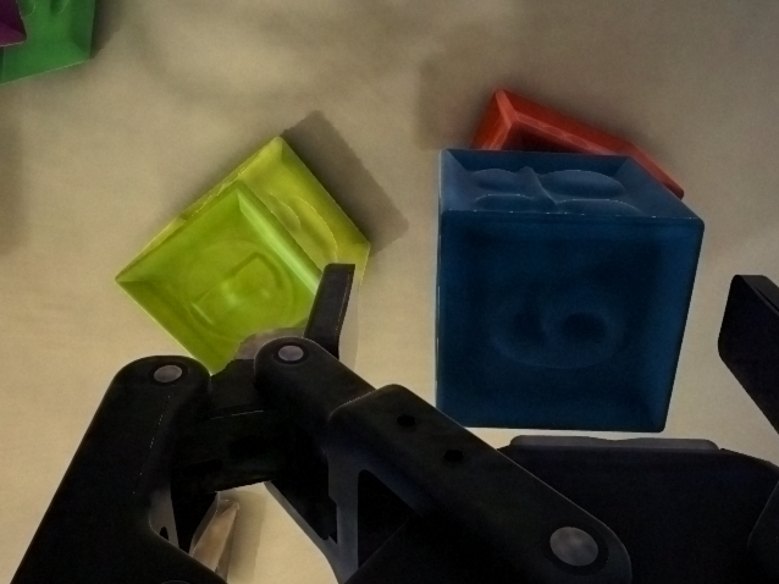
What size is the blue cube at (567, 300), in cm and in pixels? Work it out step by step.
Physical size ≈ 7.4 cm
Edge pixels: (562, 429), (573, 154)
Size in the image = √((573 − 562)² + (429 − 154)²) = 275 px
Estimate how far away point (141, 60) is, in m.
0.236
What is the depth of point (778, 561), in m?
0.070
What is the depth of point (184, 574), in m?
0.070
